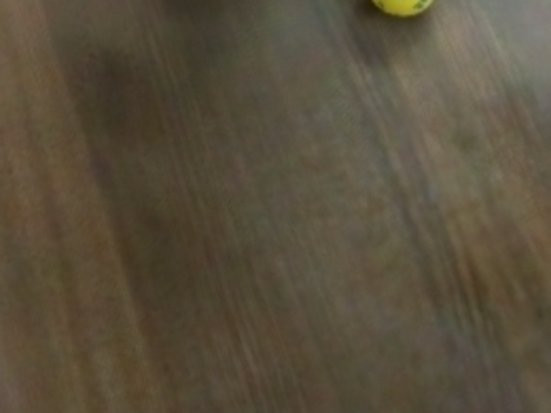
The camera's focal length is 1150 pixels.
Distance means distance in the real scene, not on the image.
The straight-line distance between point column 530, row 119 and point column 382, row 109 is 129 millimeters.
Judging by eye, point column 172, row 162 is 991 millimeters from the camera.
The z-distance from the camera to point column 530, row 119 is 984 millimeters.
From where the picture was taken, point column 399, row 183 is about 972 millimeters away.
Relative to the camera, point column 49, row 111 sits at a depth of 1014 millimeters.
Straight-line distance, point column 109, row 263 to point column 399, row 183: 252 millimeters.
